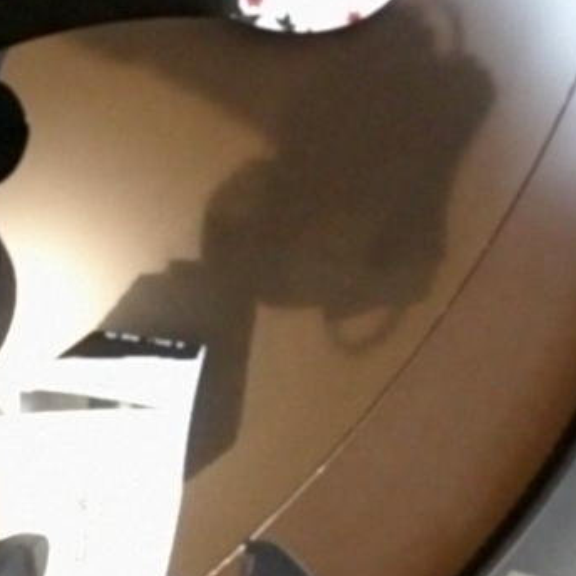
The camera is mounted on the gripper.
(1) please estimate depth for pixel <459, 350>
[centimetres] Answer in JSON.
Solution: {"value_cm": 18}
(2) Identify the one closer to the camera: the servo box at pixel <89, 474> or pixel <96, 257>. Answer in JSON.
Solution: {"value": "servo box at pixel <89, 474>"}
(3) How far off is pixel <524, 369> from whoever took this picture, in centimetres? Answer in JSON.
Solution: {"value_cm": 19}
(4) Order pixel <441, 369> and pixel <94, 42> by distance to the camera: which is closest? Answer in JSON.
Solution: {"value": "pixel <94, 42>"}
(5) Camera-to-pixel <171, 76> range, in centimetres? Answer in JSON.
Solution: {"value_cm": 14}
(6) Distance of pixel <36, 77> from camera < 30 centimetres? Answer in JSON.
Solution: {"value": true}
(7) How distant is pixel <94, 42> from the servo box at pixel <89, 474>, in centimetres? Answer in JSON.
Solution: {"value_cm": 13}
